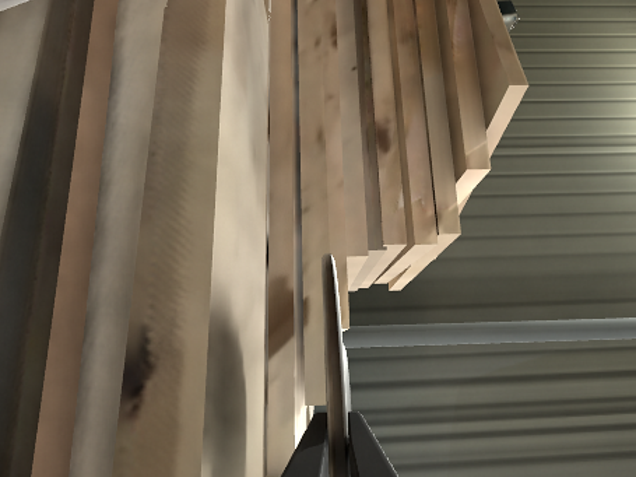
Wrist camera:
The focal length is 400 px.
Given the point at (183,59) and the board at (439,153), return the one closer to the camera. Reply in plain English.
Of the point at (183,59) and the board at (439,153), nearest the camera position is the point at (183,59).
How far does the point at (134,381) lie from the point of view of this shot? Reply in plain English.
The point at (134,381) has a depth from the camera of 4.5 inches.
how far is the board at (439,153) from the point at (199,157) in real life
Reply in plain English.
The board at (439,153) lies at a distance from the point at (199,157) of about 10.0 inches.
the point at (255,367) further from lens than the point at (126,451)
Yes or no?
Yes
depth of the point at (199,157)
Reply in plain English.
The distance from the camera to the point at (199,157) is 5.3 inches.
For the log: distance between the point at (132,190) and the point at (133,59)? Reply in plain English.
The distance separating the point at (132,190) and the point at (133,59) is roughly 2.0 inches.
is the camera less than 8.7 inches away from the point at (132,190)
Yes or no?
Yes
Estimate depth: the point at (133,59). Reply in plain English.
From the lens, the point at (133,59) is about 5.9 inches away.
